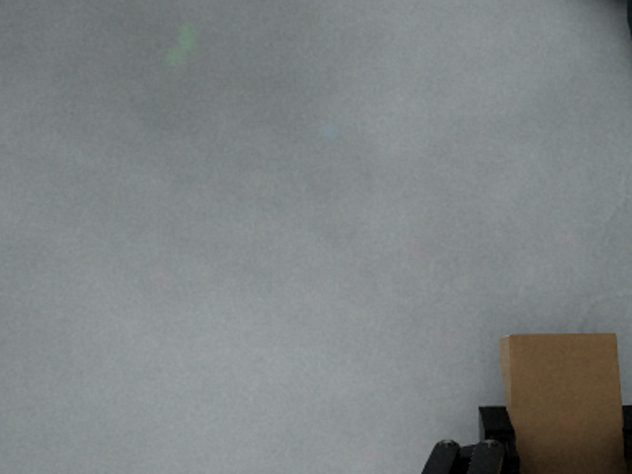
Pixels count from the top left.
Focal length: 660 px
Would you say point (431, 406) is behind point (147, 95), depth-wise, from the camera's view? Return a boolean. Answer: false
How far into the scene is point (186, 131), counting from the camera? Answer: approximately 259 millimeters
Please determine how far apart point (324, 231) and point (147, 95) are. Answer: approximately 89 millimeters
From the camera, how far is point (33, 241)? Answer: approximately 261 millimeters
